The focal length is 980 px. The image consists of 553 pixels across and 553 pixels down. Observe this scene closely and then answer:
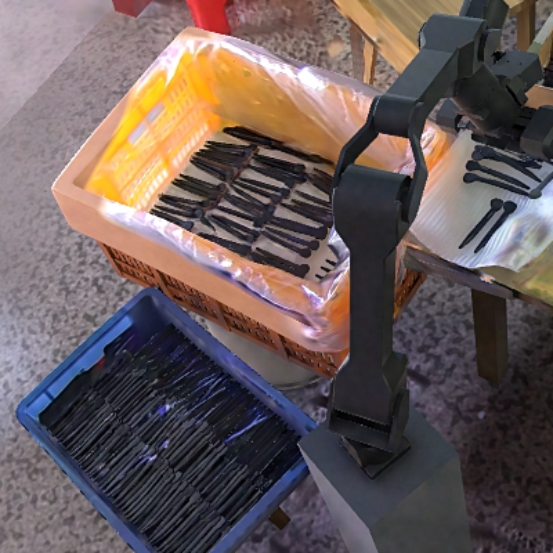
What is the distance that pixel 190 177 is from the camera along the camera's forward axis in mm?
1688

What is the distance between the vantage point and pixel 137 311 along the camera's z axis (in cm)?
158.6

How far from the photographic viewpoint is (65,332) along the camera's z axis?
2.043 meters

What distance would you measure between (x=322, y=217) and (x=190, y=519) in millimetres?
513

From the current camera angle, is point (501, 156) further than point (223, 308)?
No

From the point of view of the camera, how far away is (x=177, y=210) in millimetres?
1653

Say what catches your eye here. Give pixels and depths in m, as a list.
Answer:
- blue tray (147,317): 1.608 m
- lined orange crate (172,96): 1.599 m
- white foam sheet (441,214): 1.339 m

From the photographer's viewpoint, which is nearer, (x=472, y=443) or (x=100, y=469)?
(x=100, y=469)

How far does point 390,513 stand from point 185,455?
403 mm

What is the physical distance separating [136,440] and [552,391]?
2.484 ft

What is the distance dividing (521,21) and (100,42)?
1.153m

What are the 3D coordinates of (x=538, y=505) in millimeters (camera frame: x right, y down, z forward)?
(438, 382, 1667)

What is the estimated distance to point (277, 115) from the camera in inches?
63.70

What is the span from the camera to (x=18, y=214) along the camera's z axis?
224.4 cm

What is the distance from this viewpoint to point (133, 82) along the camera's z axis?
2.397 meters

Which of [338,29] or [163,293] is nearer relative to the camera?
[163,293]

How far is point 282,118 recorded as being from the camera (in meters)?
1.613

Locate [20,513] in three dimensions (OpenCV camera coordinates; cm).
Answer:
(-48.3, 44.6, 184.8)
